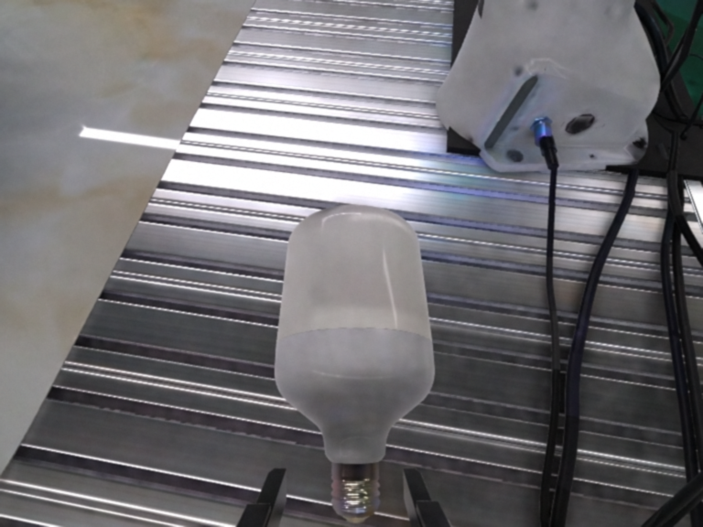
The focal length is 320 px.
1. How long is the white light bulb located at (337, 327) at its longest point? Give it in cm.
16.8 cm
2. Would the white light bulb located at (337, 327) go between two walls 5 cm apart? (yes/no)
no
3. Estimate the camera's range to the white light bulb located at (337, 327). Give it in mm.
163 mm
